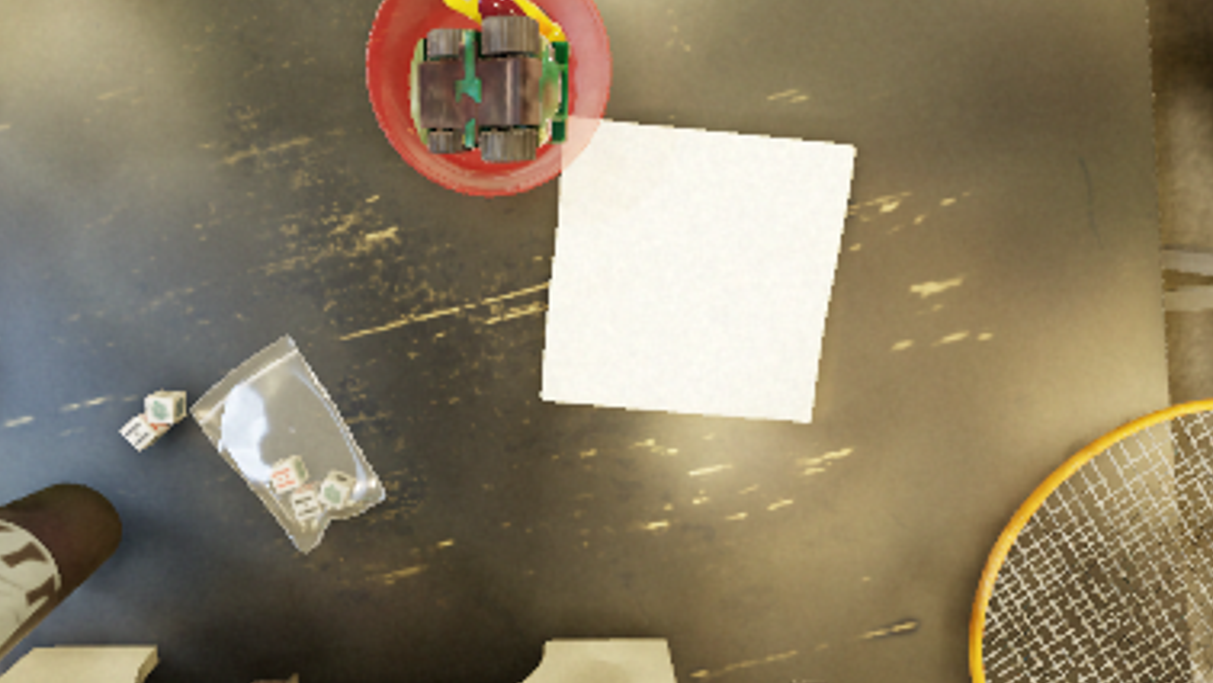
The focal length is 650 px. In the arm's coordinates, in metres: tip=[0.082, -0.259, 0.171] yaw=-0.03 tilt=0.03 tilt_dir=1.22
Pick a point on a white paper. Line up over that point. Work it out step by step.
White paper: at (653, 258)
Going straight down, the gripper lands at: (544, 367)
Offset right in the picture ≈ 0.063 m
Offset up in the picture ≈ 0.066 m
Picture right, in the arm's axes = (cos(yaw), sin(yaw)) = (cos(-0.03), sin(-0.03)) = (1.000, -0.030)
Picture up, in the arm's axes = (-sin(yaw), cos(yaw)) = (0.030, 1.000)
Move = offset right × picture right + offset up × picture up = 0.063 × (1.000, -0.030) + 0.066 × (0.030, 1.000) = (0.065, 0.064) m
Goal = tip + move = (0.082, -0.259) + (0.065, 0.064) = (0.147, -0.195) m
Distance to move = √(0.065² + 0.064²) = 0.091 m
Lined up before moving (within 0.02 m)? 0.091 ≥ 0.02, so no
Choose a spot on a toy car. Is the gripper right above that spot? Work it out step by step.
Toy car: at (470, 101)
Going straight down, the gripper lands at: (544, 367)
Offset right in the picture ≈ -0.038 m
Offset up in the picture ≈ 0.146 m
Picture right, in the arm's axes = (cos(yaw), sin(yaw)) = (cos(-0.03), sin(-0.03)) = (1.000, -0.030)
Picture up, in the arm's axes = (-sin(yaw), cos(yaw)) = (0.030, 1.000)
Move = offset right × picture right + offset up × picture up = -0.038 × (1.000, -0.030) + 0.146 × (0.030, 1.000) = (-0.034, 0.147) m
Goal = tip + move = (0.082, -0.259) + (-0.034, 0.147) = (0.048, -0.112) m
Distance to move = √((-0.034)² + 0.147²) = 0.151 m
Lined up (within 0.02 m)? 0.151 ≥ 0.02, so no
